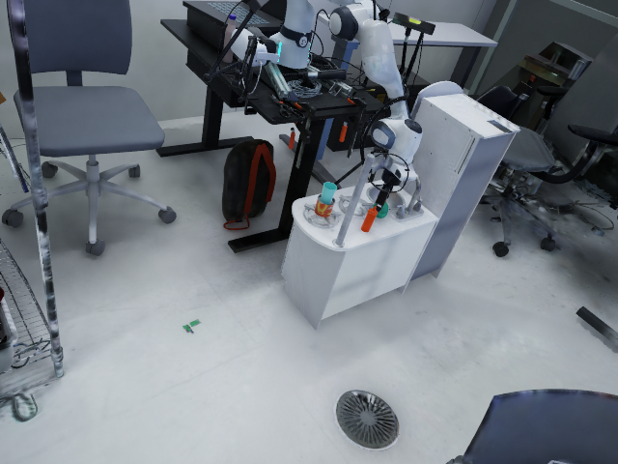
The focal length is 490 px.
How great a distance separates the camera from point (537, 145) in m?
2.724

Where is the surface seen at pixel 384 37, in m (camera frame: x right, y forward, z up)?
(0.248, 1.602, 0.637)

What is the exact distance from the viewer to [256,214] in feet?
7.928

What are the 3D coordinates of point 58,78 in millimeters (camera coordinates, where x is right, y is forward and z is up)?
(-1242, 2427, 758)

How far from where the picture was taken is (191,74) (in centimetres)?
289.0

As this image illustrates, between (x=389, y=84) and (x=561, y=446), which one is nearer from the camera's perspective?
(x=561, y=446)

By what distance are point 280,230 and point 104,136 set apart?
876mm

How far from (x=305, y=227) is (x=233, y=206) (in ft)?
2.201

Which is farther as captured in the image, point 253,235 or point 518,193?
point 518,193

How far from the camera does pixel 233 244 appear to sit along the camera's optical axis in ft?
7.195

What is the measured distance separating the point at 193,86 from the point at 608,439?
2686 mm

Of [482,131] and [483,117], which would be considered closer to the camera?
[482,131]

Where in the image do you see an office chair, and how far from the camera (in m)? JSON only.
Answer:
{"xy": [97, 108], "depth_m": 1.946}

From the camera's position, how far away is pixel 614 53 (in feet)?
7.885

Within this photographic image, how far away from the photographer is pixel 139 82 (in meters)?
2.712

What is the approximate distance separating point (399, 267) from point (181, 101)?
1737mm

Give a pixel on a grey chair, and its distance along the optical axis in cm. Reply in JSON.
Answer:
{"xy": [567, 135], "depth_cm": 266.6}

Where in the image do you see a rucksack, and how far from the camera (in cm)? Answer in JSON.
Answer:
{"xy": [256, 170], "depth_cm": 219.5}

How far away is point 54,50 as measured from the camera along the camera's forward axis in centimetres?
193.3

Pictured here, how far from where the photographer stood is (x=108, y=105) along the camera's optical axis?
1985mm
